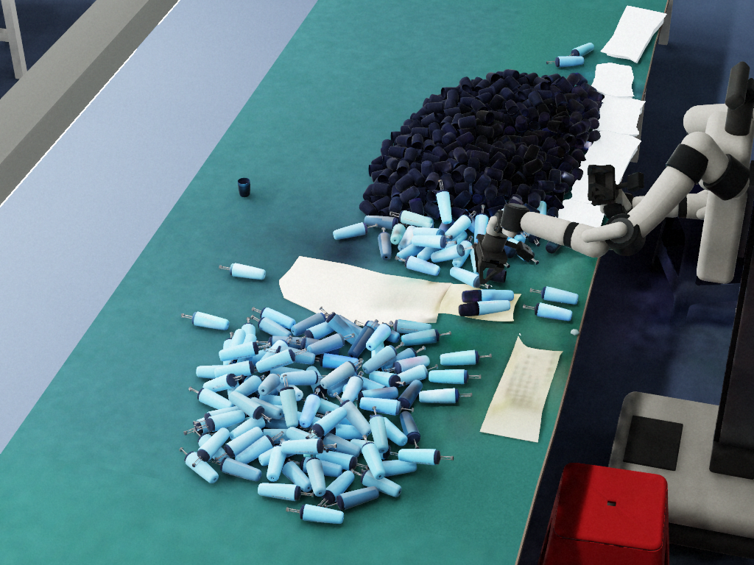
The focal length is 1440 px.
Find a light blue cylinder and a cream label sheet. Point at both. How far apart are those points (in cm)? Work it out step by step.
Light blue cylinder: pixel (211, 319), depth ≈ 370.1 cm
Cream label sheet: pixel (533, 380), depth ≈ 353.8 cm
Offset across the image ≈ 82.0 cm
Depth offset = 370.1 - 353.8 = 16.3 cm
Straight-line distance = √(offset across the image² + depth offset²) = √(82.0² + 16.3²) = 83.6 cm
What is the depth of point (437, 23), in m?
5.068
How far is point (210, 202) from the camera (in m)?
4.185
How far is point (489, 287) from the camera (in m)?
3.810
